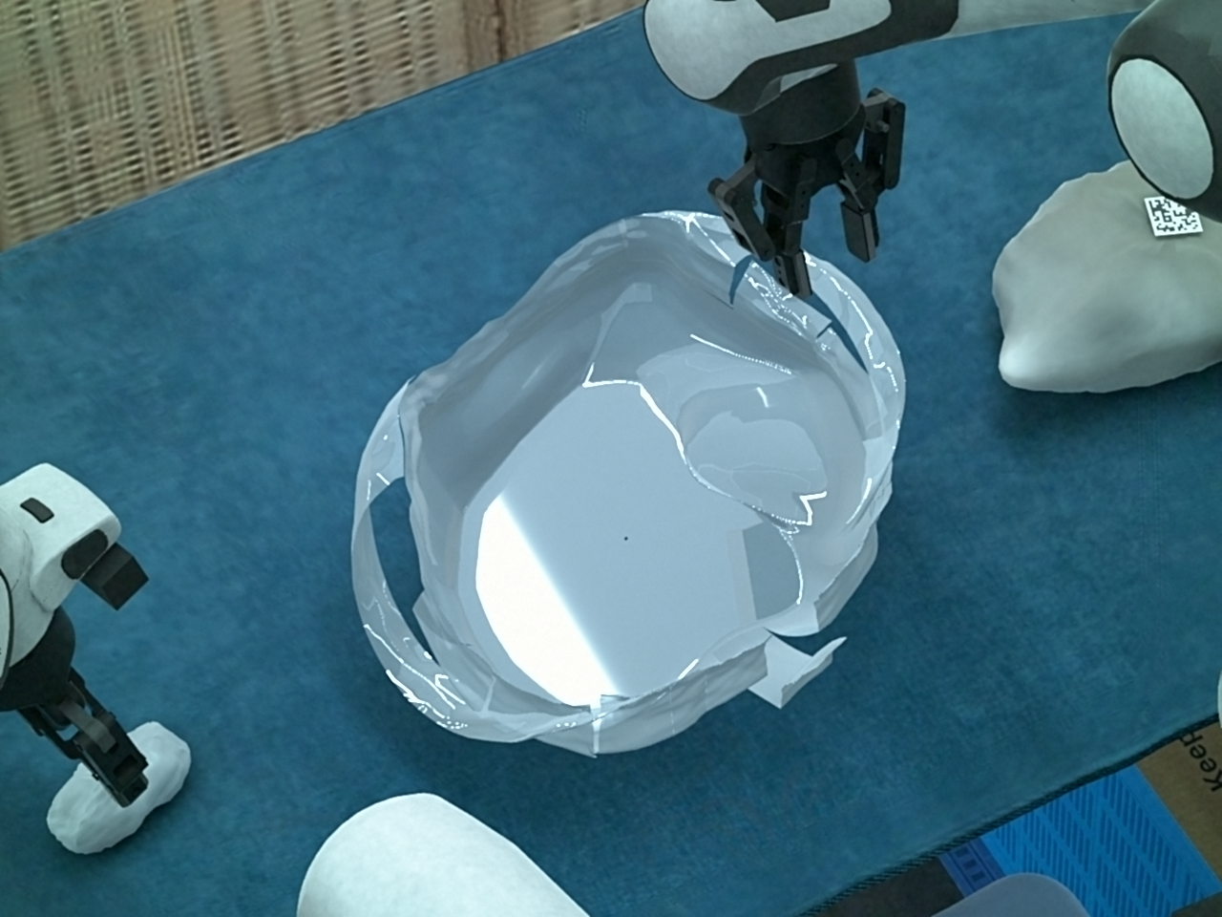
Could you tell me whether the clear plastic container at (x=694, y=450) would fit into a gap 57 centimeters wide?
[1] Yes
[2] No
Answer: [1] Yes
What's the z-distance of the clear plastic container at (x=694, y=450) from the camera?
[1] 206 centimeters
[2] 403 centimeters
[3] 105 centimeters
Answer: [1] 206 centimeters
